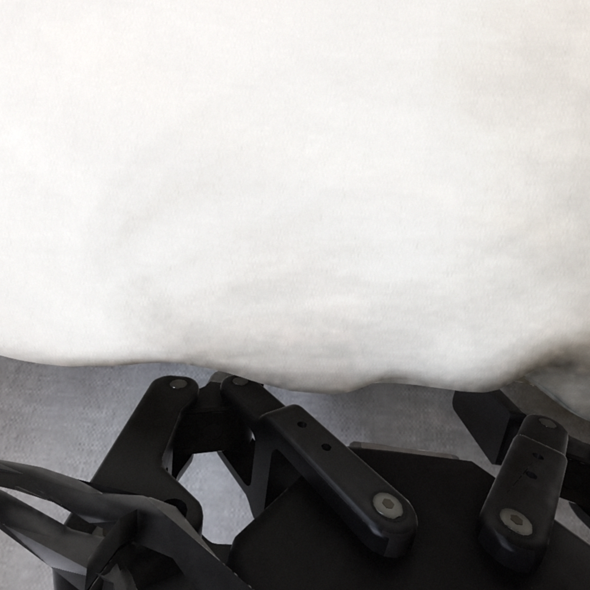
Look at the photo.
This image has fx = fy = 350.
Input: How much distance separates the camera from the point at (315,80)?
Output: approximately 8.1 cm
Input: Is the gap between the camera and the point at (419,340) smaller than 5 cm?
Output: nope
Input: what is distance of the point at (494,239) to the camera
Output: approximately 8.0 cm
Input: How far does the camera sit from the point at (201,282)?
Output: approximately 8.4 cm
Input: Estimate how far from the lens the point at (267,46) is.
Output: approximately 8.1 cm
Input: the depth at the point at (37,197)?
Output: approximately 8.2 cm
